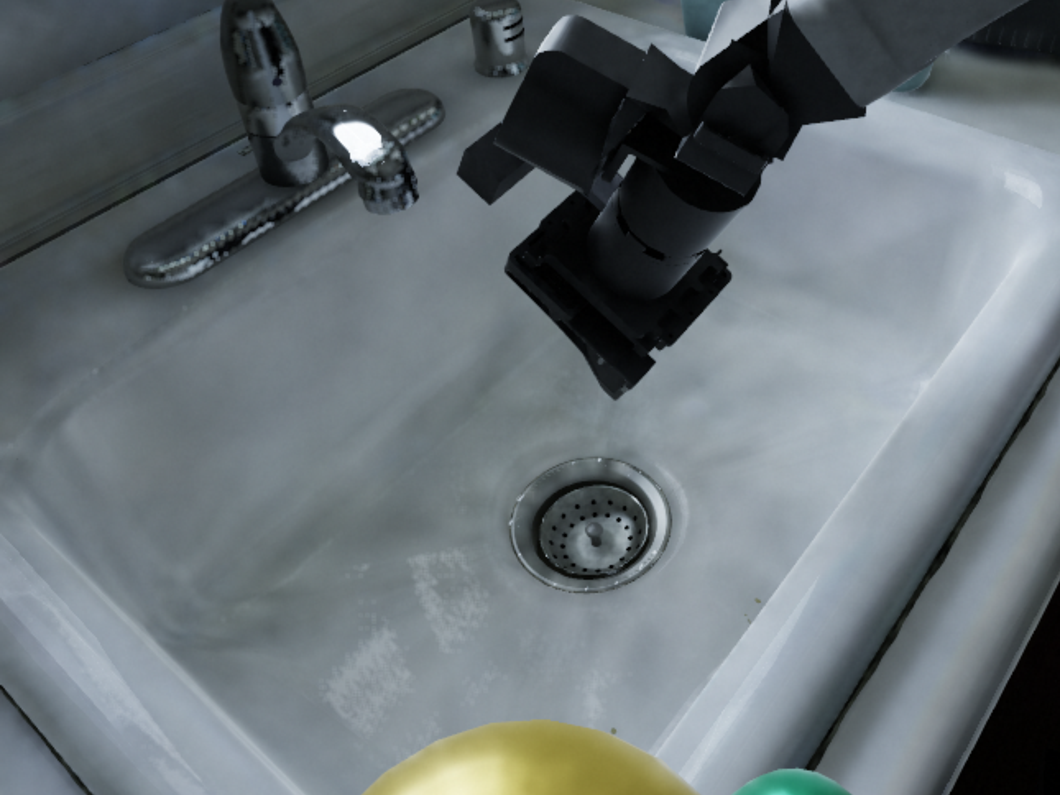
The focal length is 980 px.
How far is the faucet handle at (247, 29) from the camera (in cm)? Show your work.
Physical size ≈ 3.9 cm
Endpoints: (220, 37), (284, 20)
Size in the image = √((284 - 220)² + (37 - 20)²) = 66 px
Depth = focal length · physical size / size in the image = 980 · 3.9 / 66 = 57.9 cm
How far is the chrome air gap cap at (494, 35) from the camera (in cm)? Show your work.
Physical size ≈ 4.0 cm
Endpoints: (473, 38), (524, 33)
Size in the image = √((524 - 473)² + (38 - 33)²) = 51 px
Depth = focal length · physical size / size in the image = 980 · 4.0 / 51 = 76.9 cm
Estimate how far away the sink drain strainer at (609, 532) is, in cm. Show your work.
Physical size ≈ 8.0 cm
Endpoints: (539, 532), (649, 532)
Size in the image = 649 - 539 = 110 px
Depth = focal length · physical size / size in the image = 980 · 8.0 / 110 = 71.3 cm
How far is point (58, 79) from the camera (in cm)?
65.6
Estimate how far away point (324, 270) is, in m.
0.64
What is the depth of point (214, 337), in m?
0.59
